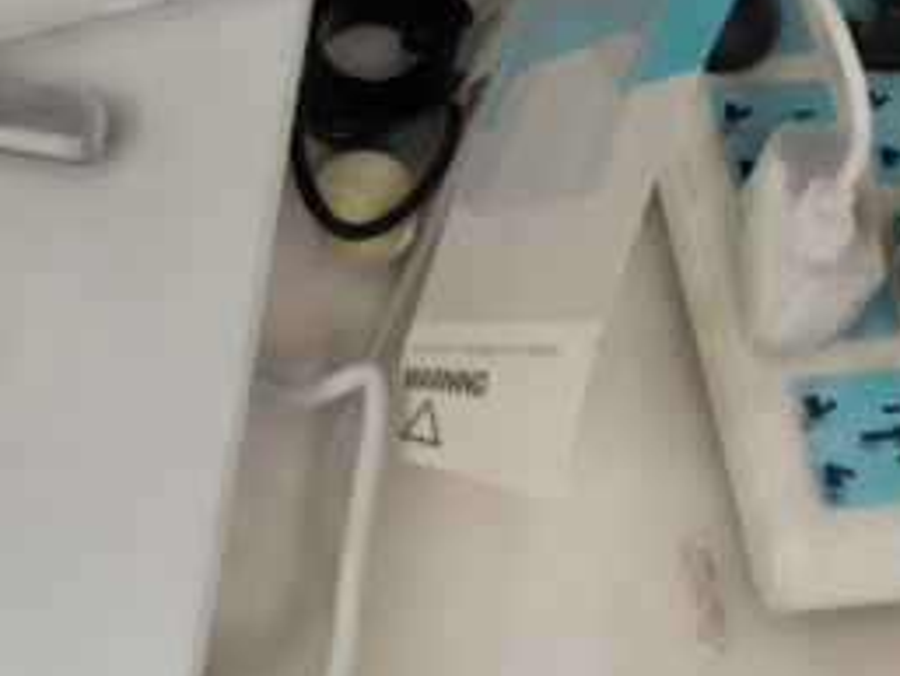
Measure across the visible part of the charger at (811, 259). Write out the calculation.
Actual span ≈ 5.9 cm
Endpoints: (795, 126), (822, 350)
Apparent span = sqrt((822 - 795)^2 + (350 - 126)^2) = 226 px
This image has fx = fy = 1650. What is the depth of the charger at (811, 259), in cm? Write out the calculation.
Distance = focal length * actual span / apparent span = 1650 * 5.9 / 226 = 43.1 cm
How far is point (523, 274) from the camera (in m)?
0.402
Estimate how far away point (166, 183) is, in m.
0.420
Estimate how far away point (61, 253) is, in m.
0.411
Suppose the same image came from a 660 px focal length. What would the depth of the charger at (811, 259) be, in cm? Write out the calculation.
Distance = focal length * actual span / apparent span = 660 * 5.9 / 226 = 17.2 cm
